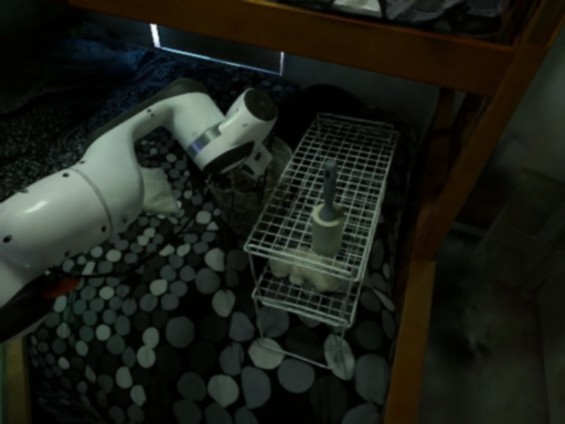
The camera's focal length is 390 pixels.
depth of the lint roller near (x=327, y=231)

approximately 75.5 cm

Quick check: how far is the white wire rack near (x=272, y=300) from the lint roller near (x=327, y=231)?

approximately 27.3 cm

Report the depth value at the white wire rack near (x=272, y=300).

approximately 93.3 cm

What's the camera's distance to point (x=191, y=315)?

approximately 108.6 cm

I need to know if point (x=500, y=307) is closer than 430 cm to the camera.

yes

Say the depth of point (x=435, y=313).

approximately 201.1 cm

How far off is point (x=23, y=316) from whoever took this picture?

approximately 48.7 cm

